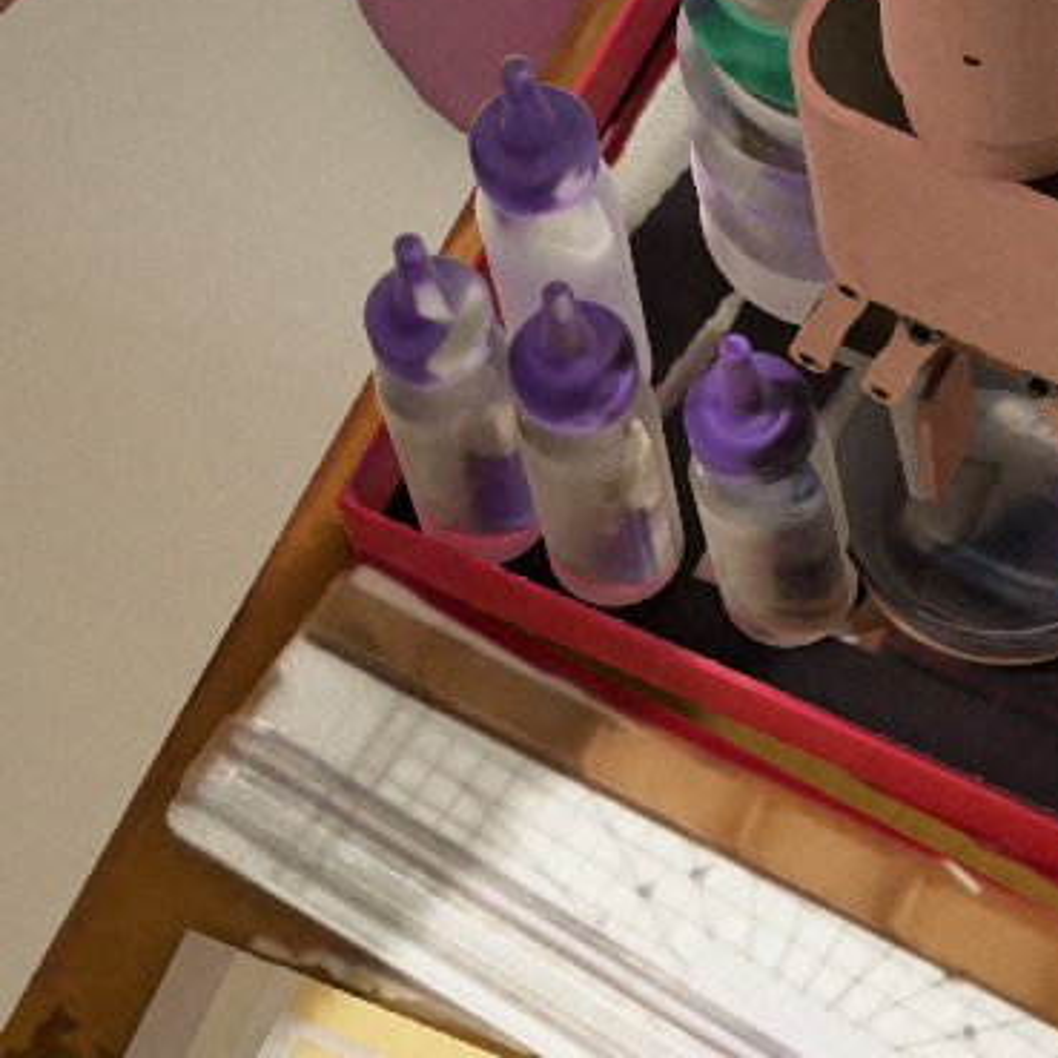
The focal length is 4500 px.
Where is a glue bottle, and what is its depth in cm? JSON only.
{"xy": [580, 497], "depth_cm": 117.7}
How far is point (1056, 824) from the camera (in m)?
1.180
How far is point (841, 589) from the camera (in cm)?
121.9
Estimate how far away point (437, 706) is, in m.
1.232
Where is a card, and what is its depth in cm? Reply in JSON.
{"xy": [210, 996], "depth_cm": 120.3}
